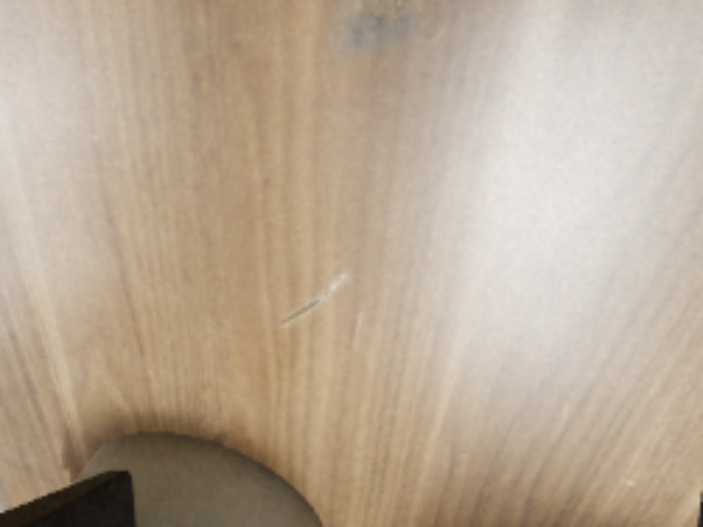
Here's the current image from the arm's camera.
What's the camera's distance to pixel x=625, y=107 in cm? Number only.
14.6
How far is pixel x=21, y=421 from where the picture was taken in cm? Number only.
30.9
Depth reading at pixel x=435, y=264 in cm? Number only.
19.0
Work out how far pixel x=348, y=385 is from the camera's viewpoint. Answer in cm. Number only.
23.5
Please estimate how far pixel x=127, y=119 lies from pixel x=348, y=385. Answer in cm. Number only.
13.2
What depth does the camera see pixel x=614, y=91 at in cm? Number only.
14.4
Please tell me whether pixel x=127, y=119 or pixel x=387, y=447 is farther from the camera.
pixel x=387, y=447
